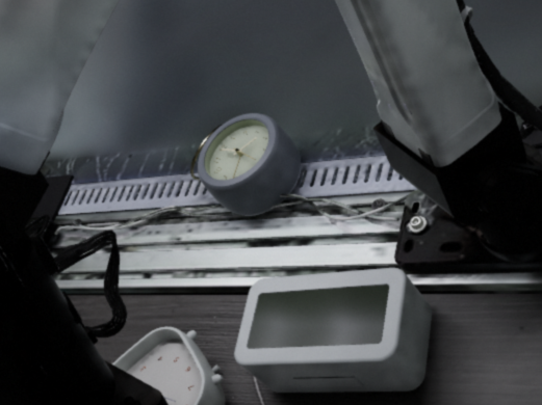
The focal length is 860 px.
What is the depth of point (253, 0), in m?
0.985
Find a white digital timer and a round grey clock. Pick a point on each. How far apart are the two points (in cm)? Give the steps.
White digital timer: at (330, 316), depth ≈ 62.0 cm
Round grey clock: at (239, 154), depth ≈ 77.7 cm
Difference across the image ≈ 14.8 cm
Depth difference = 77.7 − 62.0 = 15.7 cm
Straight-line distance = √(difference across the image² + depth difference²) = √(14.8² + 15.7²) = 21.6 cm
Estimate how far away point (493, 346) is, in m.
0.610
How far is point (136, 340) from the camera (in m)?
0.773
